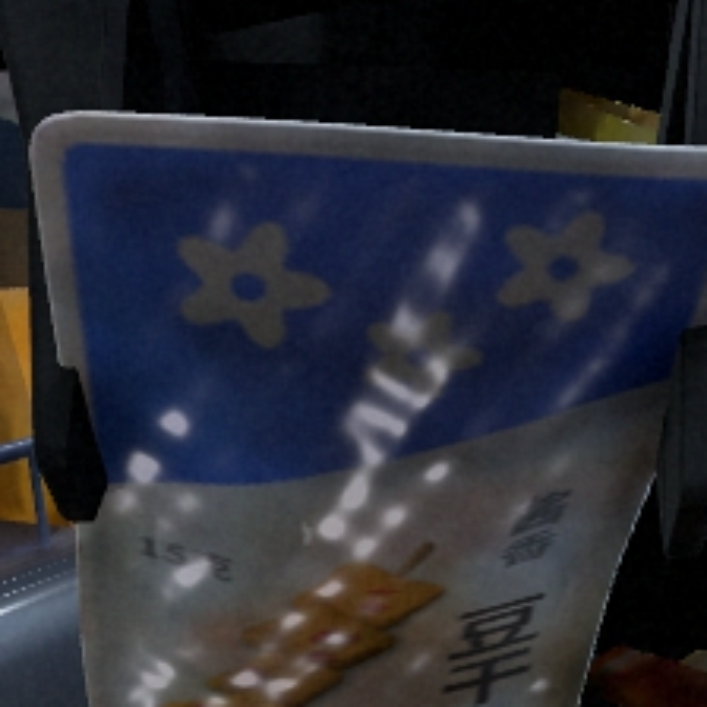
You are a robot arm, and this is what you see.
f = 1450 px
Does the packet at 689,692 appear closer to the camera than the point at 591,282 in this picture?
no
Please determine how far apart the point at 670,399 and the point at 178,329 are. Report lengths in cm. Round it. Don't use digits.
five centimetres
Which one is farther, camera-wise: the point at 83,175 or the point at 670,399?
the point at 670,399
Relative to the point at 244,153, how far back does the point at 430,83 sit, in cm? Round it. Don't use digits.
eight centimetres
